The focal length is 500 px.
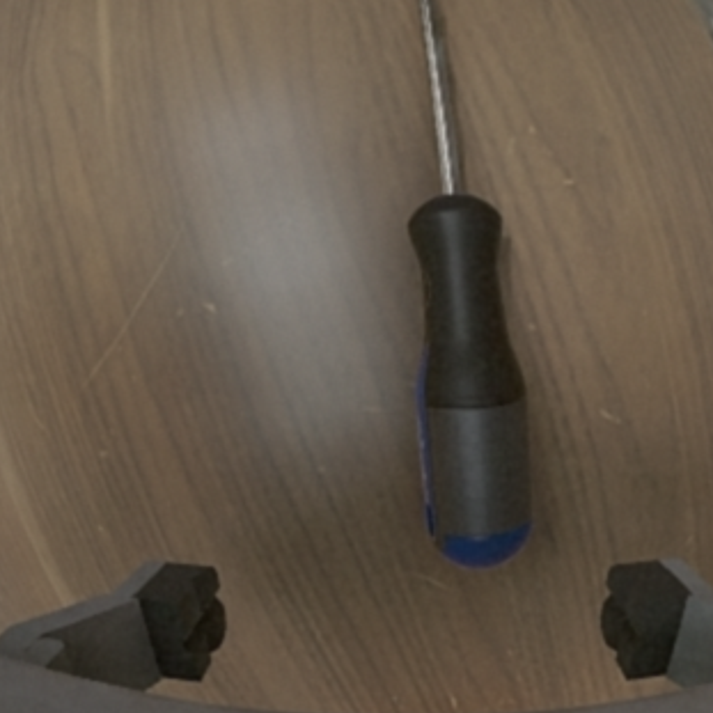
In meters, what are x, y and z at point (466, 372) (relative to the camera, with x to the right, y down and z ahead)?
(0.029, 0.004, 0.130)

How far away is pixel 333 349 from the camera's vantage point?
0.17m

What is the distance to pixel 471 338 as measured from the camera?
132 millimetres

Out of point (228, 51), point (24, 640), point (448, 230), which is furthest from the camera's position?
point (228, 51)

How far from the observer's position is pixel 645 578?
69mm

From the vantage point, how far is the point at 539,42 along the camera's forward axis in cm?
14.9

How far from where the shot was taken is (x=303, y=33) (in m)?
0.16

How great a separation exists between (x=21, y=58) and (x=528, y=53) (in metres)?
0.22

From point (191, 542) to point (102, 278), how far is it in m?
0.11

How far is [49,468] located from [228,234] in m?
0.12

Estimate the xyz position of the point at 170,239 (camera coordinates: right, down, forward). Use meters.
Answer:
(-0.067, -0.044, 0.169)

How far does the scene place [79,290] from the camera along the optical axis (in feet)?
0.57

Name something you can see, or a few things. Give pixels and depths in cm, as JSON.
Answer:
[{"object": "screwdriver", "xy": [461, 482], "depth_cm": 12.9}]

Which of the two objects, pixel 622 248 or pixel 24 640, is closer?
pixel 24 640

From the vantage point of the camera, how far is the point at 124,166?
0.556 ft

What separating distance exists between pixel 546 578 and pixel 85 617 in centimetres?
15.8

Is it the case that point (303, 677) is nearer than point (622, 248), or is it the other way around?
point (622, 248)

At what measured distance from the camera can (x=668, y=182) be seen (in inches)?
5.79
